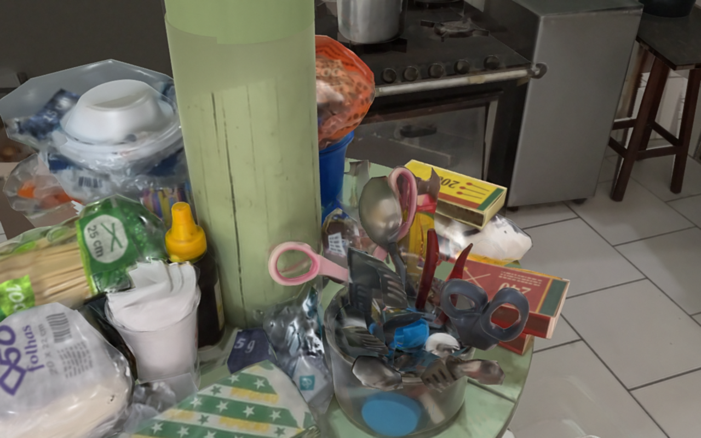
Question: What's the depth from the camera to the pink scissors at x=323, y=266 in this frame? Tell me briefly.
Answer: Depth: 562 millimetres.

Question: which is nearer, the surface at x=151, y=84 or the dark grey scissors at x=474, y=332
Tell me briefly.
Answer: Going with the dark grey scissors at x=474, y=332.

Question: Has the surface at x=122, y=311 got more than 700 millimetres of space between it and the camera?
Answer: No

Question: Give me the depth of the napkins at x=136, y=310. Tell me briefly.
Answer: Maybe 515 millimetres.

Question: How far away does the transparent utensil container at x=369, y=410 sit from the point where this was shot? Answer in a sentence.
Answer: I'd estimate 542 millimetres.

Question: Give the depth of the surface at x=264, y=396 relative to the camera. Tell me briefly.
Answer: Looks like 521 millimetres.

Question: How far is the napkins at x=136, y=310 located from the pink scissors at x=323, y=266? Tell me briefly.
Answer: Approximately 156 millimetres.

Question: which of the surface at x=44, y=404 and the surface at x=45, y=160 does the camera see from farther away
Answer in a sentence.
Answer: It would be the surface at x=45, y=160.

